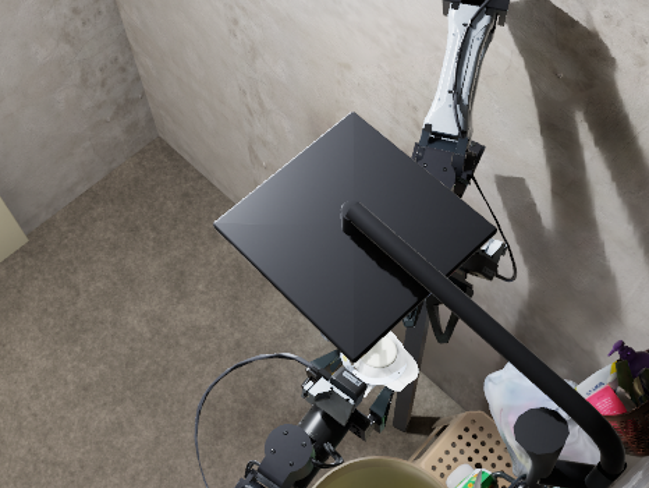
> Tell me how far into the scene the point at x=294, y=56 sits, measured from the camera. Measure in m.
Approximately 2.08 meters.
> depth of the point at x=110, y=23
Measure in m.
It's 2.78 meters away.
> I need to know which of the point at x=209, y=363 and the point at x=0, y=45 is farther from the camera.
The point at x=209, y=363 lies farther out.
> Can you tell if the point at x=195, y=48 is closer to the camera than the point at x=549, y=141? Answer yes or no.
No.
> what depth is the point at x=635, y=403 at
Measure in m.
1.59 meters, roughly.
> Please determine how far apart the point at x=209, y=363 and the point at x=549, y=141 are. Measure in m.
About 1.67 meters.
